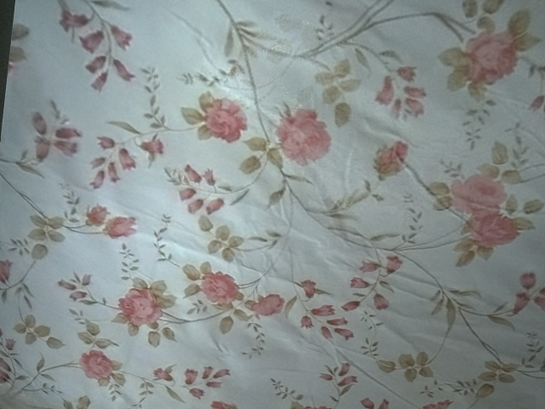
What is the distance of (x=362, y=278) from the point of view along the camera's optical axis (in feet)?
3.048

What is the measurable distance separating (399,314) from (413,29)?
1.170 feet

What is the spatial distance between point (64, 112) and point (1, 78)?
0.304 feet

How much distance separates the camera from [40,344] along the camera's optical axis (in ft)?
3.365

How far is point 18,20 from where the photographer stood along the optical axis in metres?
0.812

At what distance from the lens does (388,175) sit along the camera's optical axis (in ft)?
2.823

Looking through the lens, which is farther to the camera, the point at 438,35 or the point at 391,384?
the point at 391,384

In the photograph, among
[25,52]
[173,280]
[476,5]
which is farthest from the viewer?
[173,280]

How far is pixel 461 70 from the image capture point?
807 mm

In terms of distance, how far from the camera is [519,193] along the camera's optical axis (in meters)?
0.863

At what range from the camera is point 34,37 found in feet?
2.695

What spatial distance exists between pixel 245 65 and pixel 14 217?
351mm

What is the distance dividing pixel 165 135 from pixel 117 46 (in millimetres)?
110

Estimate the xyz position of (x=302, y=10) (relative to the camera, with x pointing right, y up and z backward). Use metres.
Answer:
(0.031, 0.200, -0.786)

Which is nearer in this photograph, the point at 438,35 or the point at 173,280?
the point at 438,35

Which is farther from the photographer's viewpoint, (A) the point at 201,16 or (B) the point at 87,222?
(B) the point at 87,222

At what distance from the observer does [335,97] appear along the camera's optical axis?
2.716 feet

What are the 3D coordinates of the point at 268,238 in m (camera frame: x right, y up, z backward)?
(-0.005, -0.040, -0.912)

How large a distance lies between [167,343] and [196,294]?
0.088 metres

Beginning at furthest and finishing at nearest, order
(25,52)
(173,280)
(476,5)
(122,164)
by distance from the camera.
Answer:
(173,280) > (122,164) > (25,52) > (476,5)

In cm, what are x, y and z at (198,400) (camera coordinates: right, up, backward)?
(-10.1, -26.9, -104.5)

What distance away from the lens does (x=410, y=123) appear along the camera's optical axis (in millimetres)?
835

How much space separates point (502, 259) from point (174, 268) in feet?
1.308
